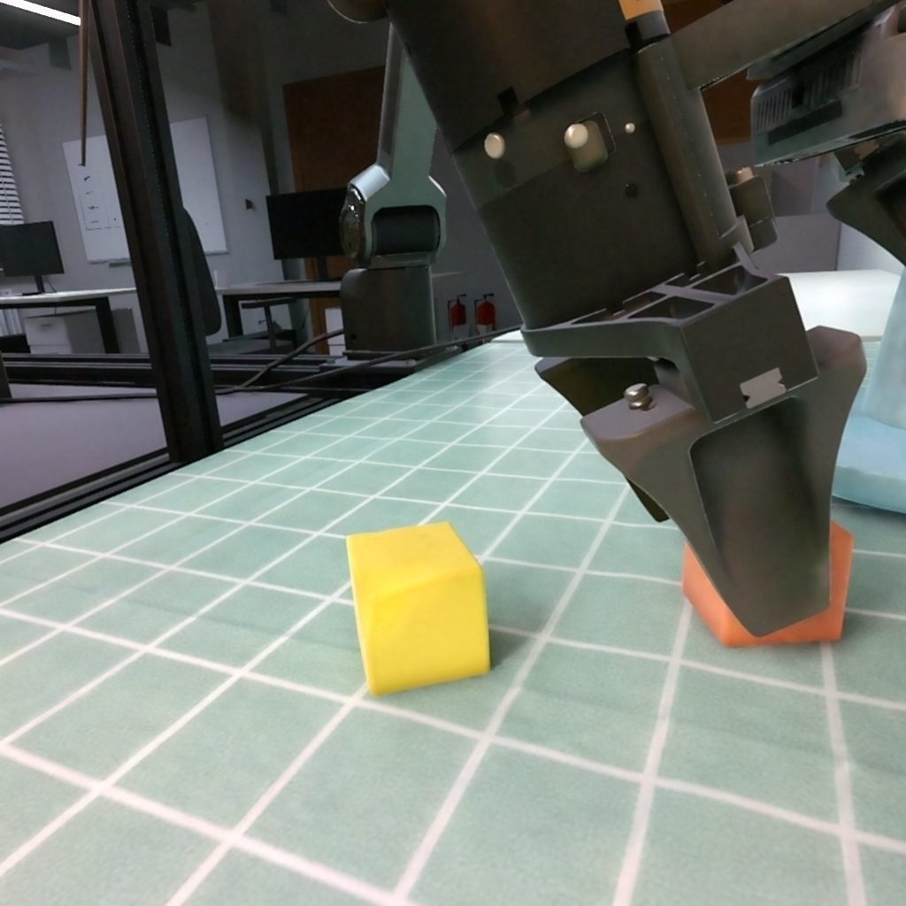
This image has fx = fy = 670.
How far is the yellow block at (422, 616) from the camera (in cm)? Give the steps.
True span ≈ 4.6 cm
Opposite edges: (409, 526), (432, 683)
Span in pixels = √((432 − 409)² + (683 − 526)²) = 159 px
Distance from the camera = focal length × true span ÷ span in pixels = 670 × 4.6 ÷ 159 = 19.4 cm
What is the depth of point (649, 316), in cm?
13.7
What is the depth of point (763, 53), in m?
0.146
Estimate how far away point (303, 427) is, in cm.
47.8
